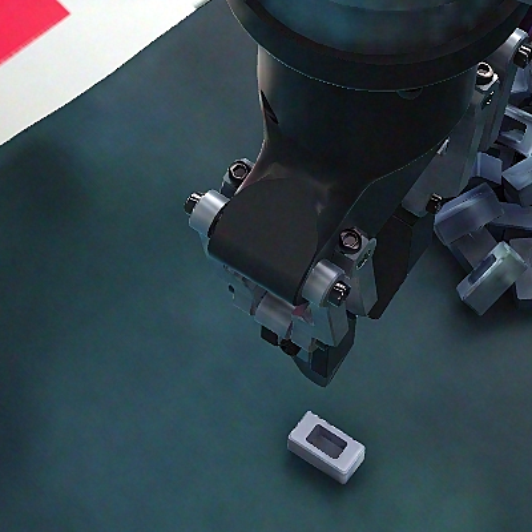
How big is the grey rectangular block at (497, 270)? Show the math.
Physical size ~ 2.0 cm
Endpoints: (466, 303), (516, 252)
Size in pixels = sqrt((516 - 466)**2 + (303 - 252)**2) = 71 px
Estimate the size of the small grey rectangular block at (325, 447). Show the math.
Physical size ~ 2.1 cm
Endpoints: (295, 427), (357, 468)
Size in pixels = sqrt((357 - 295)**2 + (468 - 427)**2) = 74 px
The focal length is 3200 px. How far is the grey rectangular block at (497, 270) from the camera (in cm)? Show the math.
Distance = focal length * physical size / size in pixels = 3200 * 2.0 / 71 = 90.1 cm
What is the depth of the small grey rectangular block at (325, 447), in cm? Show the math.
Distance = focal length * physical size / size in pixels = 3200 * 2.1 / 74 = 90.8 cm
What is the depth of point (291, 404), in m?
0.904
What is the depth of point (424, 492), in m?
0.891
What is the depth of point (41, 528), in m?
0.886
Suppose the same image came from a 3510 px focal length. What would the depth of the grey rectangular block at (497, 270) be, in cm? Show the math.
Distance = focal length * physical size / size in pixels = 3510 * 2.0 / 71 = 98.9 cm
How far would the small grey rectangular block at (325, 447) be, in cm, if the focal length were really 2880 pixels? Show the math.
Distance = focal length * physical size / size in pixels = 2880 * 2.1 / 74 = 81.7 cm
